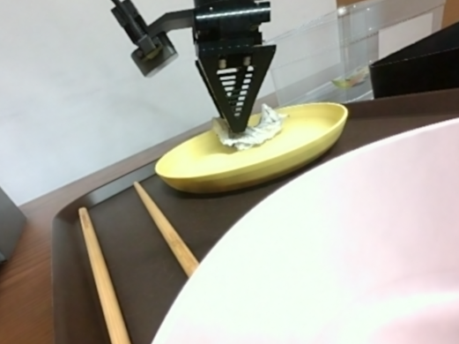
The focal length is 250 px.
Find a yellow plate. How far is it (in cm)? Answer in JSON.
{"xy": [322, 129], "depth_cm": 24.4}
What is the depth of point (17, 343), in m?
0.127
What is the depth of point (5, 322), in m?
0.146
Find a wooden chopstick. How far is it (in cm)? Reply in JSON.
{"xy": [111, 307], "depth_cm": 11.0}
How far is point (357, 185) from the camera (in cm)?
6.3
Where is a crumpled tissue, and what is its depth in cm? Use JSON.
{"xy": [256, 134], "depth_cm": 26.8}
